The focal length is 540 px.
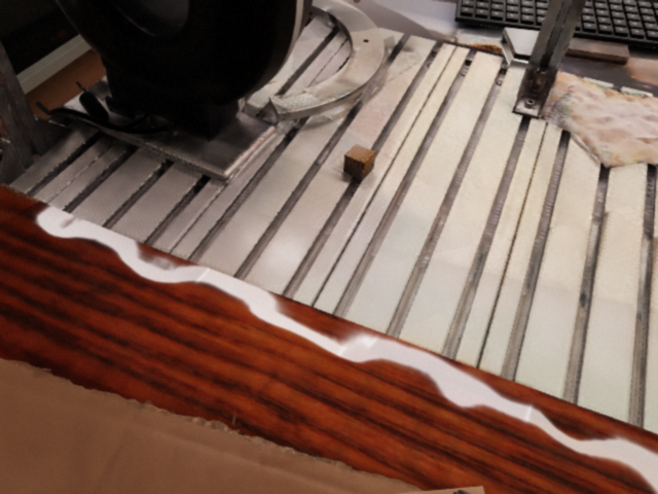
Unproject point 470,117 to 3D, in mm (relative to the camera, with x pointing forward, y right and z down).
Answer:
(538, 141, -129)

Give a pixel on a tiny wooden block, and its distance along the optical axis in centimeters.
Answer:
(357, 164), 46.2 centimeters

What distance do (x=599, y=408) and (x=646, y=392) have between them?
0.04 metres

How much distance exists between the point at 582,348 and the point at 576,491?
0.11m

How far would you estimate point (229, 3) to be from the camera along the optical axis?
37.8cm

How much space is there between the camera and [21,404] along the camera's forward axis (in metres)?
0.32

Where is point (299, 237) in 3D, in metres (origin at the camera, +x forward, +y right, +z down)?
(0.427, -0.023, -0.008)

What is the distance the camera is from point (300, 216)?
44.2cm

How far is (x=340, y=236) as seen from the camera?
16.90 inches

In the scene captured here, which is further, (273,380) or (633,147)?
(633,147)

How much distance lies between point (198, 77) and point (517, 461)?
1.198 feet

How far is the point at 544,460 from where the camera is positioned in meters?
0.32

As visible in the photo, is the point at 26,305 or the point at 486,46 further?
the point at 486,46

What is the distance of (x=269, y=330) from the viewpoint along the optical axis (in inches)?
14.52

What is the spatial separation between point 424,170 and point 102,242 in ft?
0.91

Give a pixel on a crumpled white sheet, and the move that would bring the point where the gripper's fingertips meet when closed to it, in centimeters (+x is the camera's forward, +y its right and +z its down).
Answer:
(629, 130), offset (37.3, 29.0, -18.6)

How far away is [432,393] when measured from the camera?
0.34m

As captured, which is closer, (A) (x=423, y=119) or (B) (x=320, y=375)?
(B) (x=320, y=375)

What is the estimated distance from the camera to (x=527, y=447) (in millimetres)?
323

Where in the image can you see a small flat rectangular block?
(584, 48)
